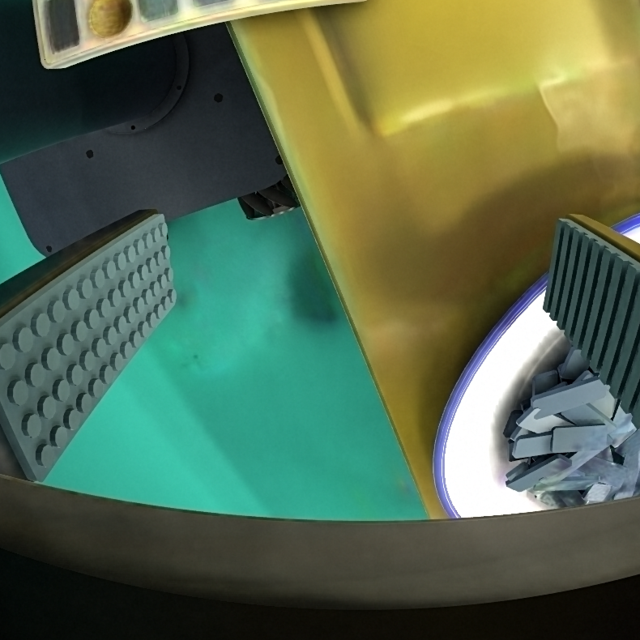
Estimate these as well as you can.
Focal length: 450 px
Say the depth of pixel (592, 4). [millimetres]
112

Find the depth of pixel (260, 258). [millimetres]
970

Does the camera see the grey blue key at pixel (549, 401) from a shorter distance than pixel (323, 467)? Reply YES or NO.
YES

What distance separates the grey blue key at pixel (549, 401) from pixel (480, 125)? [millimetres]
110

